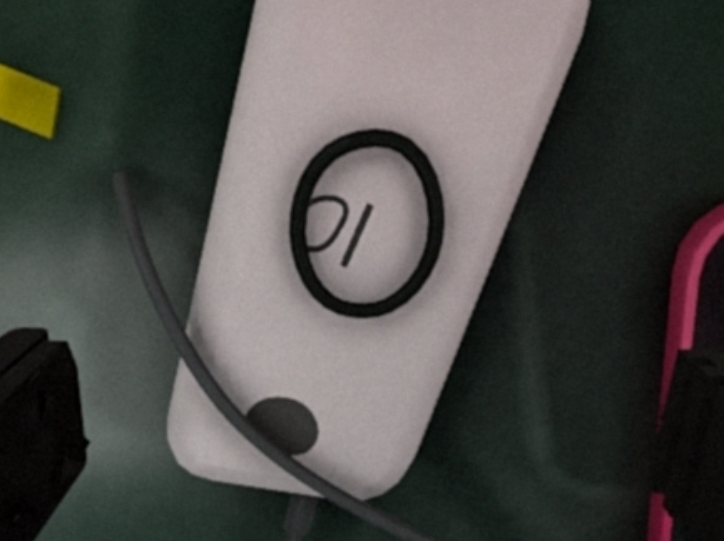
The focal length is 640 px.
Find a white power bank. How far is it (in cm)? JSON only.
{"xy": [450, 62], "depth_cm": 14.1}
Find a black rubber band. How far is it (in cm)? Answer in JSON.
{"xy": [335, 146], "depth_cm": 14.3}
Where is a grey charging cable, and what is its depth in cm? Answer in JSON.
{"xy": [318, 485], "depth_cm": 17.5}
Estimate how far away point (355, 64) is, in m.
0.14
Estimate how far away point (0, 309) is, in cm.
18.8
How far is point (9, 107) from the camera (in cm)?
16.6
